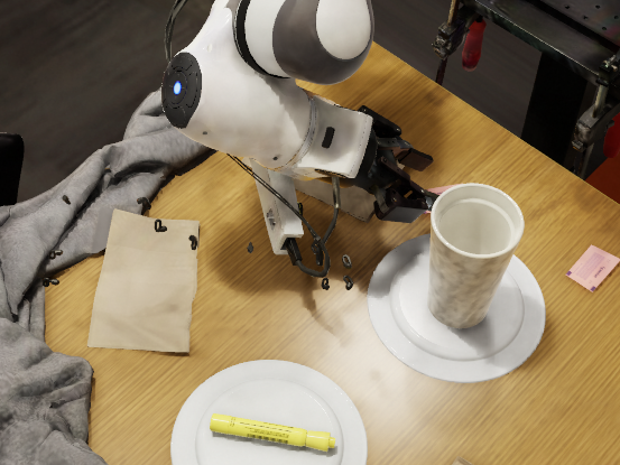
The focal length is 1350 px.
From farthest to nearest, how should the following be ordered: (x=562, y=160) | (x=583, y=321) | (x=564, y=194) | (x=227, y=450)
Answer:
(x=562, y=160) > (x=564, y=194) > (x=583, y=321) > (x=227, y=450)

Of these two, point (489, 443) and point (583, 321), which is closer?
point (489, 443)

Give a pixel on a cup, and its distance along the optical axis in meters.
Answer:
(465,229), 1.356 meters

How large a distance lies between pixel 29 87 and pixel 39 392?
140.5cm

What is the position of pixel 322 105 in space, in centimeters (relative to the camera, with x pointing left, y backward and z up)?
(-1.2, -131.3, 12.4)

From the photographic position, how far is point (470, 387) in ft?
4.466

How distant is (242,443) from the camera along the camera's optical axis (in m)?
1.300

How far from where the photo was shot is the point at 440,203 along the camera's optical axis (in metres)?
1.304

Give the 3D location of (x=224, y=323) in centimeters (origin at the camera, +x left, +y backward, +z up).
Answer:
(8.7, -139.2, -9.3)

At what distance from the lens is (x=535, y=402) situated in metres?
1.354

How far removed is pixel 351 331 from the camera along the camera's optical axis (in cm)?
139.4

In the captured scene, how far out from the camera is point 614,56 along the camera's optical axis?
1.446 meters

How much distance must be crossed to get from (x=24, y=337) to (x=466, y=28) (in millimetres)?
646

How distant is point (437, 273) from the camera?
4.348 feet

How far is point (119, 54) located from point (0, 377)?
1.489 m

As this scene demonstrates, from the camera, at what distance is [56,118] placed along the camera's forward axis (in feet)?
8.420

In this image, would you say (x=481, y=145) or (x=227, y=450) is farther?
(x=481, y=145)

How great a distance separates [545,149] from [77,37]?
1.252m
